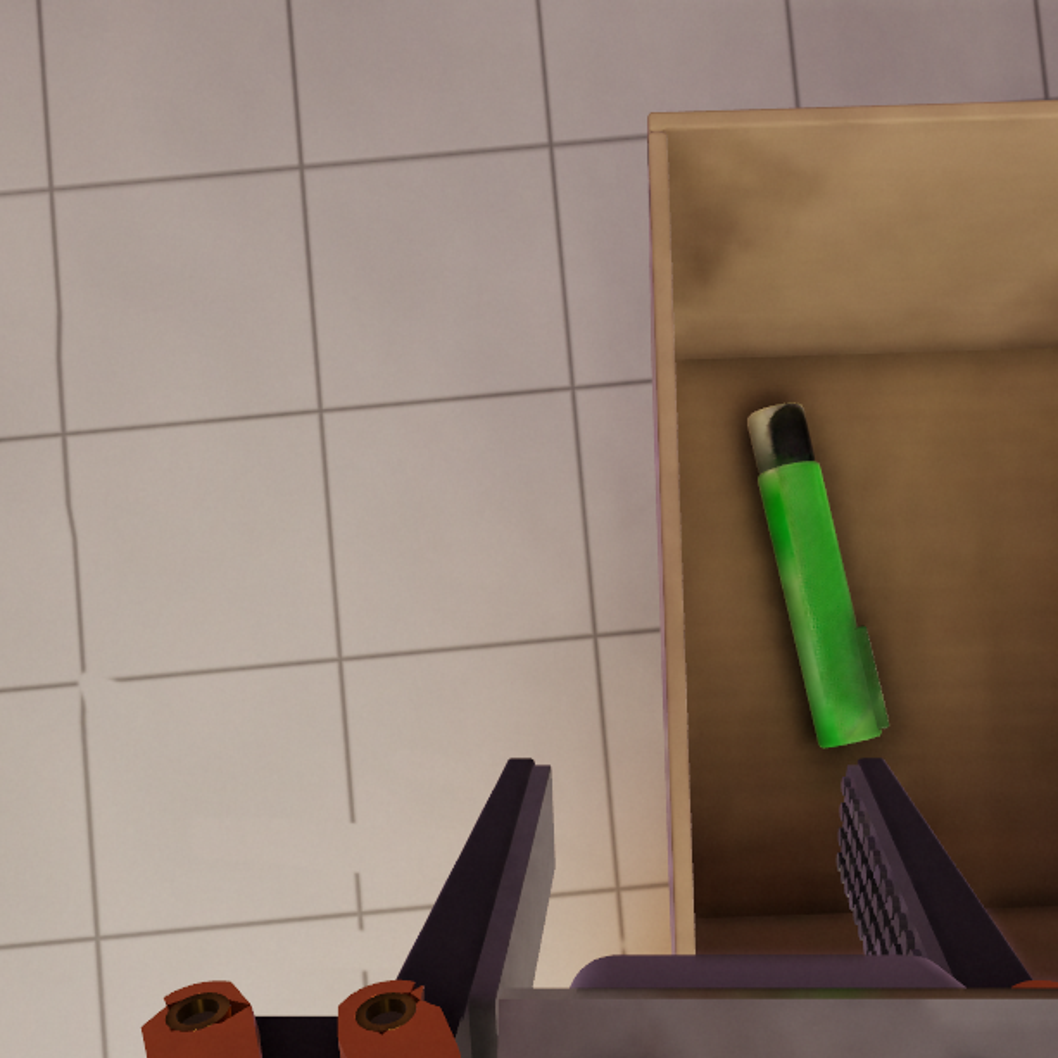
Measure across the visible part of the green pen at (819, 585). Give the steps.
Physical size ≈ 11.0 cm
Edge pixels: (778, 406), (855, 741)
Apparent size = √((855 − 778)² + (741 − 406)²) = 344 px
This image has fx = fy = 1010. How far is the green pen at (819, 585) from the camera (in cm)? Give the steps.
Depth = focal length × physical size ÷ apparent size = 1010 × 11.0 ÷ 344 = 32.3 cm
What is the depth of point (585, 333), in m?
1.368
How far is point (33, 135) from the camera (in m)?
1.378
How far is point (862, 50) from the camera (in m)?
1.387
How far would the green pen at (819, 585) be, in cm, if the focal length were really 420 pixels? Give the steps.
Depth = focal length × physical size ÷ apparent size = 420 × 11.0 ÷ 344 = 13.4 cm
